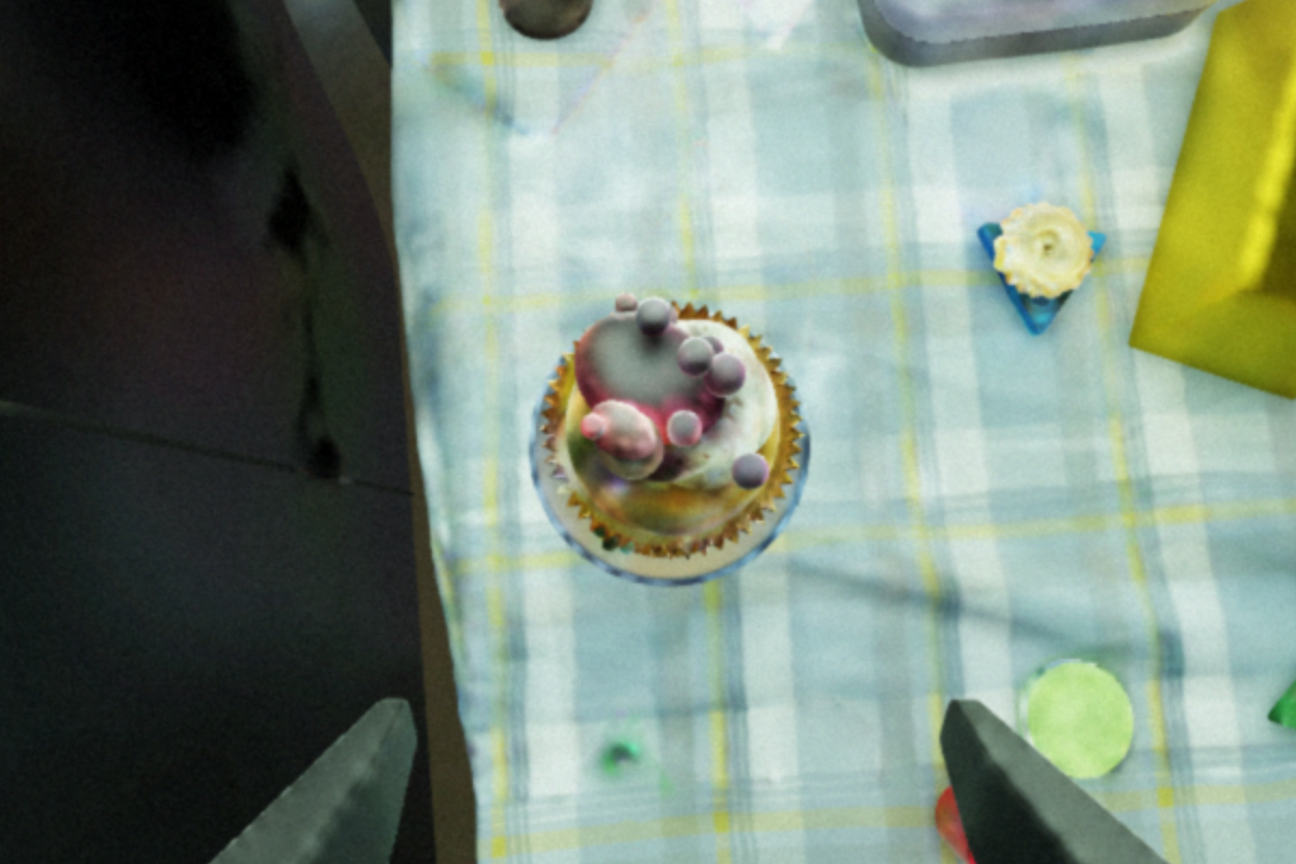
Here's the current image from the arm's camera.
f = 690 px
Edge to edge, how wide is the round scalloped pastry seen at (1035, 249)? roughly 4.0cm
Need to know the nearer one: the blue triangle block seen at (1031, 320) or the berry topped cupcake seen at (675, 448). That's the berry topped cupcake.
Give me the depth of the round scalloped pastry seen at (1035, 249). Approximately 28.7cm.
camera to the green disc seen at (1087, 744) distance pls Looks like 27.3cm.
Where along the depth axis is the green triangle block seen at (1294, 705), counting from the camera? About 27.3cm from the camera.
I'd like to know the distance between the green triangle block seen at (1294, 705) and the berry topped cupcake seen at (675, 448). About 29.4cm.
